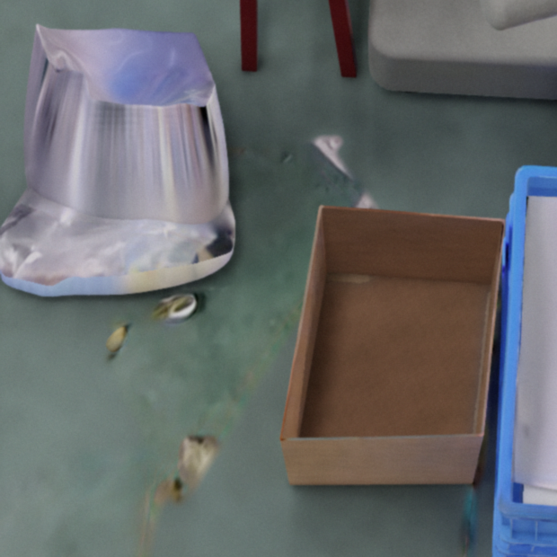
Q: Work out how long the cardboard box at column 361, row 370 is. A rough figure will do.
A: 0.6 m
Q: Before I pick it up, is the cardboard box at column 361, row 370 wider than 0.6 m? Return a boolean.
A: false
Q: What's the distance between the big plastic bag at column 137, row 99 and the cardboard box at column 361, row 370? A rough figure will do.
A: 0.7 m
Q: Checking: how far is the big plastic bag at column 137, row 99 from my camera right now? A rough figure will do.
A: 4.1 m
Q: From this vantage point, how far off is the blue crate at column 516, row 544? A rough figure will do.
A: 3.8 m
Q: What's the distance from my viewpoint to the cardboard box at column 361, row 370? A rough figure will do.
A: 4.3 m
